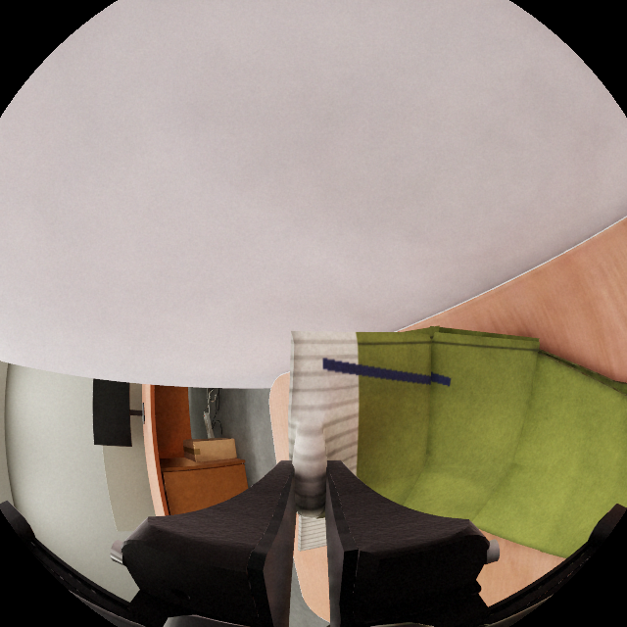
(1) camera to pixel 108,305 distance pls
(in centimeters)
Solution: The depth is 11.8 cm.
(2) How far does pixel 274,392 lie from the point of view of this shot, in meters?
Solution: Looks like 0.368 m.
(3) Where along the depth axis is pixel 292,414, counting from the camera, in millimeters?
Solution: Pixel 292,414 sits about 97 mm away.
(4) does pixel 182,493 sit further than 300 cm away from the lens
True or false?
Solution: false
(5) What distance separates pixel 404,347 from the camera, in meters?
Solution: Looks like 0.130 m.
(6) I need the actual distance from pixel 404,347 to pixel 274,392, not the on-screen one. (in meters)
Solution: Best guess: 0.280 m.
